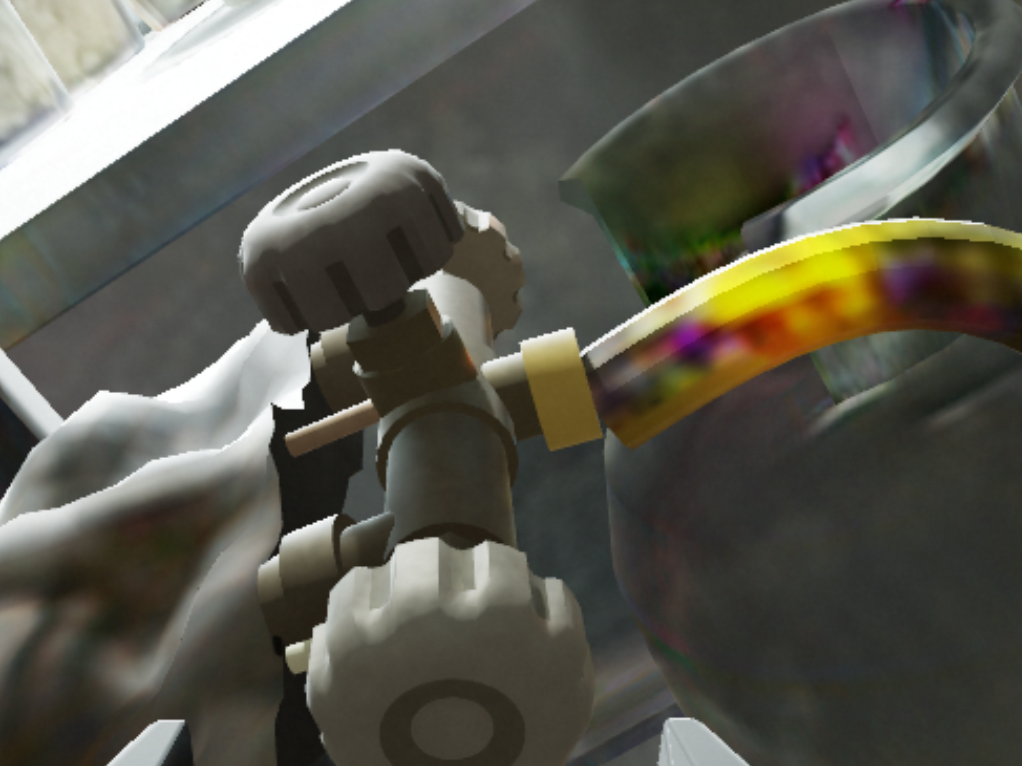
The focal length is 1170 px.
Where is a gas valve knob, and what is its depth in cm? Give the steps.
Location: (508, 670)
Opposite edges: (306, 675), (593, 675)
Size in the image = 593 − 306 = 287 px
Actual size ≈ 2.8 cm
Distance = focal length × actual size / size in the image = 1170 × 2.8 / 287 = 11.4 cm
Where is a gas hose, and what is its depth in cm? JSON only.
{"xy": [999, 305], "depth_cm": 15.3}
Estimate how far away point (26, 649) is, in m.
0.151
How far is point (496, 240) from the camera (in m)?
0.204
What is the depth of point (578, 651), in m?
0.113
